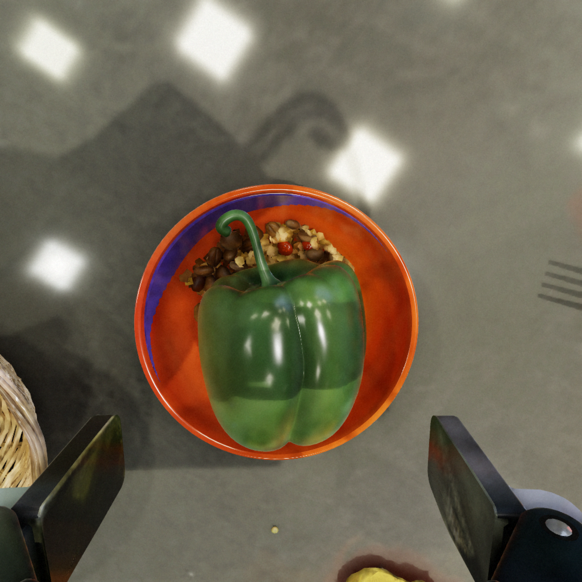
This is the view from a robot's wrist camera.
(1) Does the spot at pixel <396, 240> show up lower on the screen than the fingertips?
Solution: no
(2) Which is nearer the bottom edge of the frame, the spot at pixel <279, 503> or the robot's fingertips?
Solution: the spot at pixel <279, 503>
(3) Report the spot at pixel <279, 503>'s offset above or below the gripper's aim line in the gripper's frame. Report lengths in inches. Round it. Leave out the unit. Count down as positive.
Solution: 5
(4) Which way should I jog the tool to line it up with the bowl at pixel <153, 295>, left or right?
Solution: left
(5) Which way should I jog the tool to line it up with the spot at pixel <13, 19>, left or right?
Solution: left
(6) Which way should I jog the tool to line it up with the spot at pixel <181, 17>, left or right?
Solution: left
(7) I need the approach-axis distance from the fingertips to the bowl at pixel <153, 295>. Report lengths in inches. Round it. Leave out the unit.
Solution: 3
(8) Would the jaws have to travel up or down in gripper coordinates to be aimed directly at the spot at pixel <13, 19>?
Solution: up
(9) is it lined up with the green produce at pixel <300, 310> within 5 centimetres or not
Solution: yes
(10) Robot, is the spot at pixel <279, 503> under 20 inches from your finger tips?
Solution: yes
